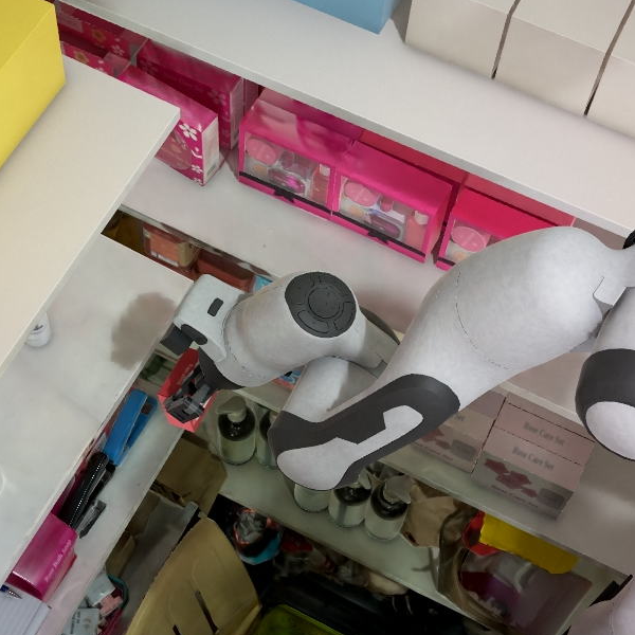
<question>between the spot at pixel (617, 108) and the blue stapler seen at (134, 415) which is further from camera</question>
<answer>the blue stapler seen at (134, 415)</answer>
<question>Out of the spot at pixel (470, 533) and the spot at pixel (397, 628), which one is the farther away?</question>
<answer>the spot at pixel (397, 628)</answer>
<question>Is the spot at pixel (533, 412) more in the foreground than the spot at pixel (451, 289)? Yes or no?</question>
<answer>no</answer>
<question>Checking: how far is the spot at pixel (397, 628) from the blue stapler seen at (134, 415)? No need to be exact.</question>
<answer>3 ft</answer>
